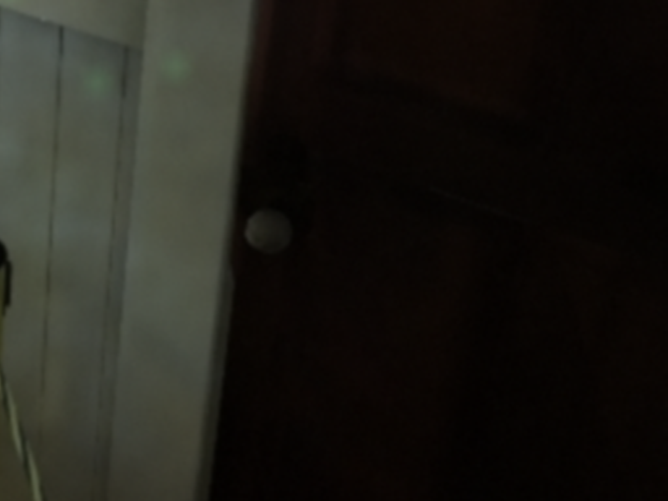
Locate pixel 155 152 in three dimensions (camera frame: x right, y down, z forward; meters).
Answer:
(-0.218, -0.120, 3.158)

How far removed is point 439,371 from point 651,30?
2.008ft

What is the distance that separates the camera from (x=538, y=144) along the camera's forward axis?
9.733 feet

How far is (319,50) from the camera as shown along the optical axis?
3010 millimetres

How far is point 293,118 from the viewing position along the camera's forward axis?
10.088 ft

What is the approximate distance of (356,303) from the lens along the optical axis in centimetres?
322.3

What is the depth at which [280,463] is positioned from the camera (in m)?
3.455

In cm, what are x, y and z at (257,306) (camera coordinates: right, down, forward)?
(-9.8, 7.1, 328.3)

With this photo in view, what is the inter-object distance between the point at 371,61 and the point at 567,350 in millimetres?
441

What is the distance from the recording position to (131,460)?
3.512m

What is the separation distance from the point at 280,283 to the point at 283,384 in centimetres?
18.2

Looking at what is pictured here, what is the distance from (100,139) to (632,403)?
0.728m

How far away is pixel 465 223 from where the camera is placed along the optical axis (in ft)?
10.116

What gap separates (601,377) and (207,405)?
56.1cm

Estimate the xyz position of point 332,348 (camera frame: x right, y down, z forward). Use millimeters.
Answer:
(-2, 124, 3284)

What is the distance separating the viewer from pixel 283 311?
328.2cm

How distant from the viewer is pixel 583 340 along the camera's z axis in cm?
312.4
